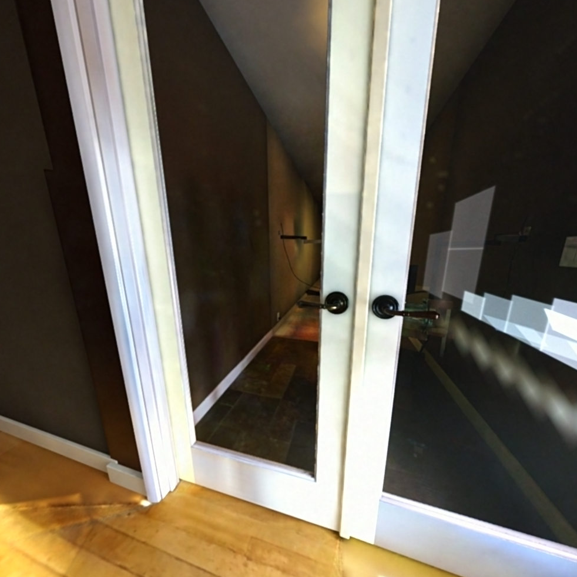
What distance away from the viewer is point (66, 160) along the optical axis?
666 millimetres

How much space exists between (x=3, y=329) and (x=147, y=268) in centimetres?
93.7

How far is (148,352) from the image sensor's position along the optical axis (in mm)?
754

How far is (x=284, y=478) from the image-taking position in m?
0.738

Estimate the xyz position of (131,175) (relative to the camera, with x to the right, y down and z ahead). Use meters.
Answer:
(-0.509, -0.367, 0.671)

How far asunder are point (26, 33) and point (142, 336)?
96.9 centimetres

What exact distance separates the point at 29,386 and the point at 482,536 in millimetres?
1963

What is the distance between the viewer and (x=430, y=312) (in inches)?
17.53

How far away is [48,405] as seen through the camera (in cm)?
100.8

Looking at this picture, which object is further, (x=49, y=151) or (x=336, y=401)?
(x=49, y=151)

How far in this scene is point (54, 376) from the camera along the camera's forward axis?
939 millimetres

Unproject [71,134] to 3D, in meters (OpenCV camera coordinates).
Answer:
(-0.664, -0.472, 0.641)

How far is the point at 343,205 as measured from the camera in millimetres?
515

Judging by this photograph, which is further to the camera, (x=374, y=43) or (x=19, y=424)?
(x=19, y=424)

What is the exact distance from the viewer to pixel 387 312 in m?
0.482

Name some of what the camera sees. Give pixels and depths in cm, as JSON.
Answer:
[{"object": "door", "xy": [231, 164], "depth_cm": 59.6}]

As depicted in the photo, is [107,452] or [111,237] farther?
[107,452]

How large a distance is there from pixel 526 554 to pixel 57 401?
1874 millimetres
